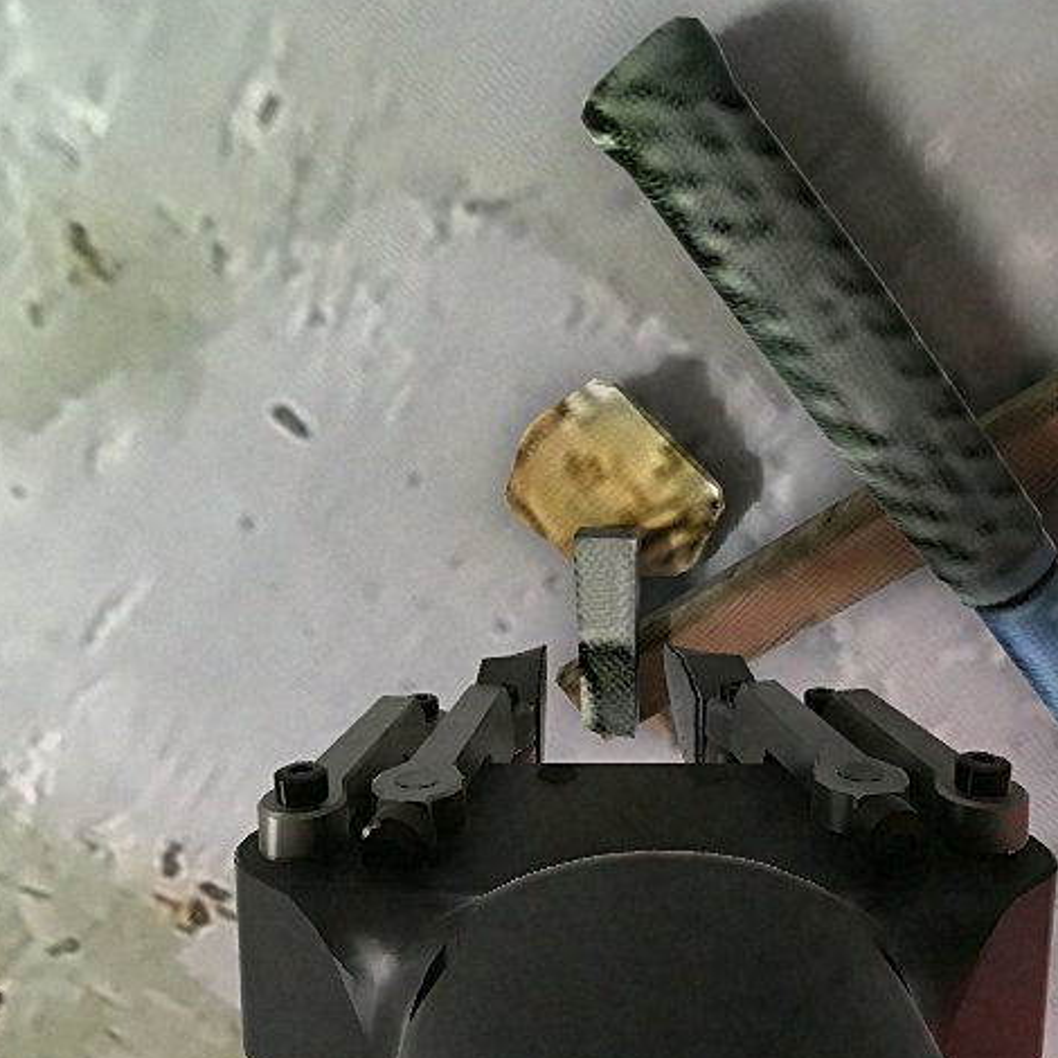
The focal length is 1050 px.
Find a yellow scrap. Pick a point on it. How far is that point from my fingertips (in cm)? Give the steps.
Where the fingertips would meet: at (605, 656), depth ≈ 23.5 cm
Yellow scrap: at (599, 444), depth ≈ 25.0 cm
Forward = object depth - fingertip depth = 25.0 - 23.5 = 1.5 cm
Right of the fingertips ≈ -0.1 cm
Down from the fingertips ≈ -4.8 cm
Straight-line distance = sqrt(forward^2 + right^2 + down^2) = sqrt(1.5^2 + (-0.1)^2 + (-4.8)^2) = 5.0 cm
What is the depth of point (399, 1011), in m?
0.10
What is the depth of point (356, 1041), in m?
0.10
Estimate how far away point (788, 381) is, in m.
0.23
